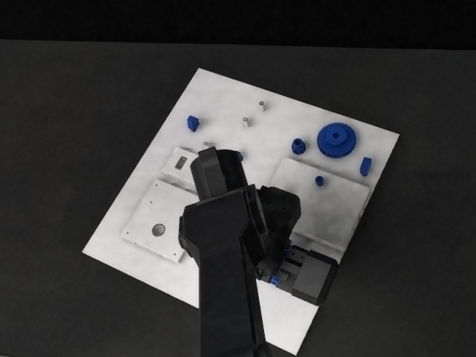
**How wide should I open the fingers to get around the large blue gear located at (x=344, y=140)?
a) 12.4 cm
b) 17.6 cm
c) 8.8 cm
d) 6.2 cm**
d) 6.2 cm

